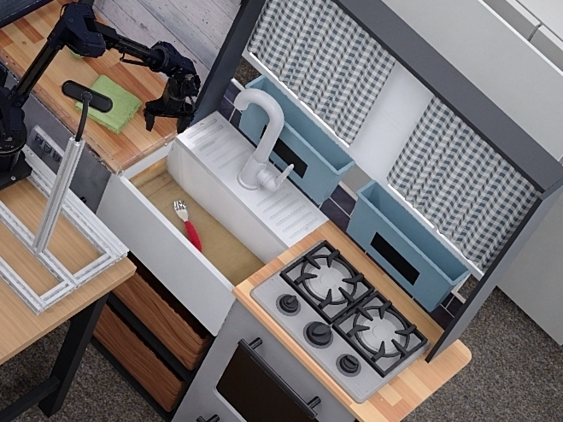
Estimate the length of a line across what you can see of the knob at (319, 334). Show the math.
Actual span ≈ 4.8 cm
Opposite edges: (306, 334), (331, 334)
Span in pixels = 331 − 306 = 25 px
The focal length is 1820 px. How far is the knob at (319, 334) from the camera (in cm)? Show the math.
Distance from the camera = focal length × actual span / span in pixels = 1820 × 4.8 / 25 = 349.4 cm
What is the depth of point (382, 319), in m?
3.406
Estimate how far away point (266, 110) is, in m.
3.394
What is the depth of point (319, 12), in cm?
328.5
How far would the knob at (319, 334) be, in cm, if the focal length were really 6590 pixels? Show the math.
Distance from the camera = focal length × actual span / span in pixels = 6590 × 4.8 / 25 = 1265.3 cm
